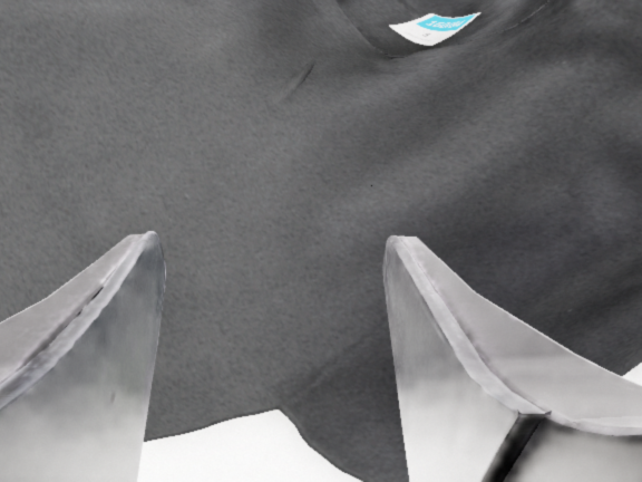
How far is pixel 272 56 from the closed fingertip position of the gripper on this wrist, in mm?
110

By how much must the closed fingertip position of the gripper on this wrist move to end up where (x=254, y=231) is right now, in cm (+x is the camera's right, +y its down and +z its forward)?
(-1.2, 0.0, 10.1)

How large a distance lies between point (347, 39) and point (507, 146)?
60mm

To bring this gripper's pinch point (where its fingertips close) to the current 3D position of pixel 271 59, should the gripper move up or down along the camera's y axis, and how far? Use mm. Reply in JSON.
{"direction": "up", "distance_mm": 54}

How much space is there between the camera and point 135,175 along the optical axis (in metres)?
0.242

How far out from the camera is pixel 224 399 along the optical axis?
0.828 feet

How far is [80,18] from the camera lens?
23.8 cm

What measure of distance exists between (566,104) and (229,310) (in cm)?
12.4

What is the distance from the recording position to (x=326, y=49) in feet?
0.778

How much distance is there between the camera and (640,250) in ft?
0.805

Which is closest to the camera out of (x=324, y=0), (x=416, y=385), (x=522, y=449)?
(x=522, y=449)

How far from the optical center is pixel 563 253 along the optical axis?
24.3cm

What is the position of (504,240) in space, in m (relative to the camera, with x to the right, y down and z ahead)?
(0.059, 0.000, 0.245)

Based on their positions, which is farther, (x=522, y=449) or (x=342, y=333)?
(x=342, y=333)

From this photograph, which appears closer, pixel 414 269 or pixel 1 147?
pixel 414 269

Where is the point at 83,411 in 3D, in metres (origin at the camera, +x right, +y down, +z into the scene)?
(-0.031, 0.022, 0.099)

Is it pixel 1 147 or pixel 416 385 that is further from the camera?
pixel 1 147

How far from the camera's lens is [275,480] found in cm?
26.6

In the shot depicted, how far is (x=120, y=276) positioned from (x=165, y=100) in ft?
0.431

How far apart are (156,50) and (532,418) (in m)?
0.200

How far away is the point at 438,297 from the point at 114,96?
0.163 metres

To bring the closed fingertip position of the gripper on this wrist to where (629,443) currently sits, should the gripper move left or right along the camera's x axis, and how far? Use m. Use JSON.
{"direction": "right", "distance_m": 0.030}

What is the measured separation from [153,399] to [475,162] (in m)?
0.129

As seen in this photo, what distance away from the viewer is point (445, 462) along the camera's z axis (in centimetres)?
10.0

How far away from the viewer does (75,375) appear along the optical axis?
0.095m

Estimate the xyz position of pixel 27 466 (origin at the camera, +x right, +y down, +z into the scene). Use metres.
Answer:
(-0.030, 0.023, 0.079)

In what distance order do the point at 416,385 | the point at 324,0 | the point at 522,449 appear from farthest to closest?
the point at 324,0 > the point at 416,385 > the point at 522,449
